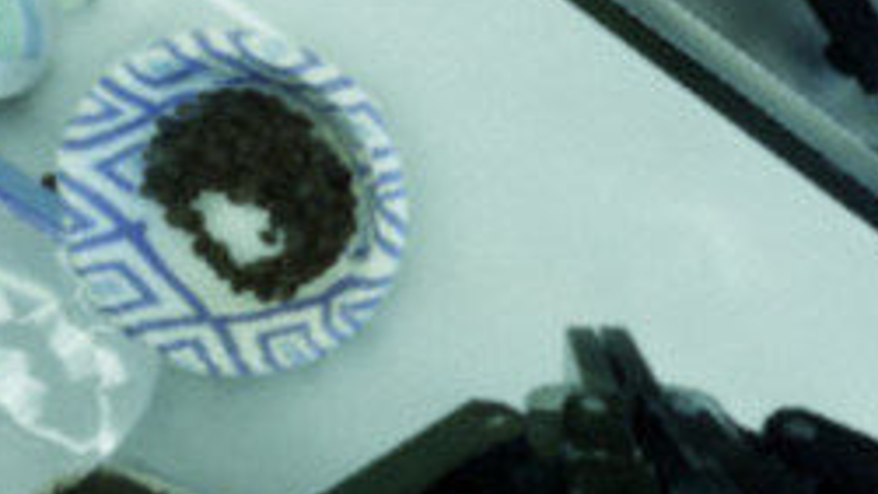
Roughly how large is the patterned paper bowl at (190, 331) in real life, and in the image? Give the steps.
Real size ~ 14.9 cm
Edges: (190, 31), (274, 370)
Apparent size = sqrt((274 - 190)**2 + (370 - 31)**2) = 349 px
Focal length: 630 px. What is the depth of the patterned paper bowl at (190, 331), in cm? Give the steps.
Distance = focal length * real size / apparent size = 630 * 14.9 / 349 = 26.9 cm
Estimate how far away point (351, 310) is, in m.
0.275
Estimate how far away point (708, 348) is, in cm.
31.1
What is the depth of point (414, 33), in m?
0.297
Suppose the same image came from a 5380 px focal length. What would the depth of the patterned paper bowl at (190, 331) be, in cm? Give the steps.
Distance = focal length * real size / apparent size = 5380 * 14.9 / 349 = 229.7 cm
